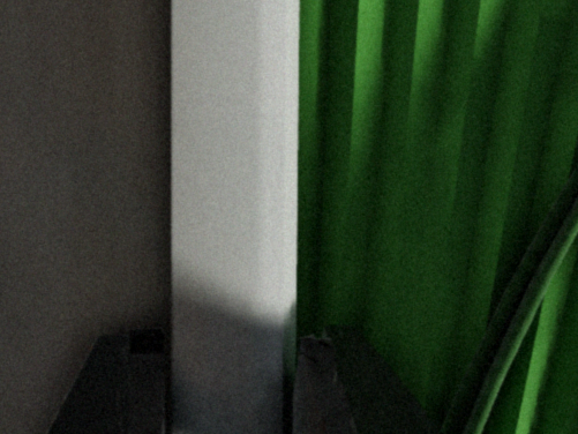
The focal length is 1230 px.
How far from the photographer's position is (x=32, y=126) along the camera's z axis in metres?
0.105

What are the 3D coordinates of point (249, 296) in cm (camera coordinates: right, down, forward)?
(-0.3, 0.6, 8.9)

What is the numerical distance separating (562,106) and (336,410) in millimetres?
50

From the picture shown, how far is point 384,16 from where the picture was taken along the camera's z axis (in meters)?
0.121

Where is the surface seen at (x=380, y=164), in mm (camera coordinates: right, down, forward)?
(9, -5, 121)

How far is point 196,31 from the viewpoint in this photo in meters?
0.088

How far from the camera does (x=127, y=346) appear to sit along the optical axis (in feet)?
0.305

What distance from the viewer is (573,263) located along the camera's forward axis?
0.389 ft

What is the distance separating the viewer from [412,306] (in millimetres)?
119

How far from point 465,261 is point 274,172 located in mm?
35

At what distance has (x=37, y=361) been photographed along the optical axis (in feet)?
0.348

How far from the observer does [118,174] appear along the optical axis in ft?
0.339

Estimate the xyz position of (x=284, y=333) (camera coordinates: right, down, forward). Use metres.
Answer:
(0.000, 0.009, 0.092)

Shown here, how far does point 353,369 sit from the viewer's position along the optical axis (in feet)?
0.292
